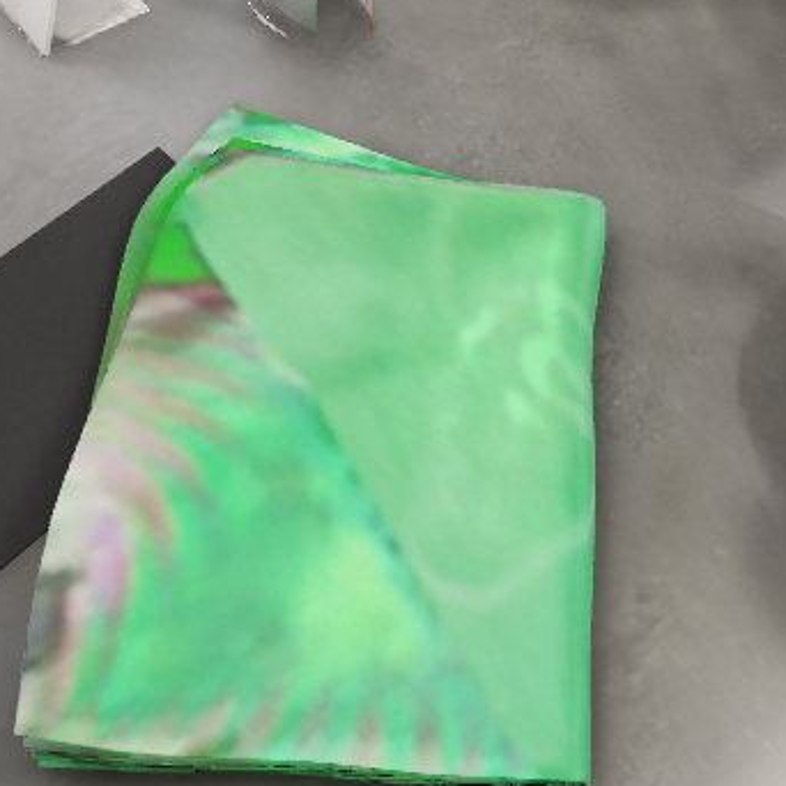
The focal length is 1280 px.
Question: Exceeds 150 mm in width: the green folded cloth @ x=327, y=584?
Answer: yep

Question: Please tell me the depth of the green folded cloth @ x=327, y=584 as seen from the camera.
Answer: 573 mm

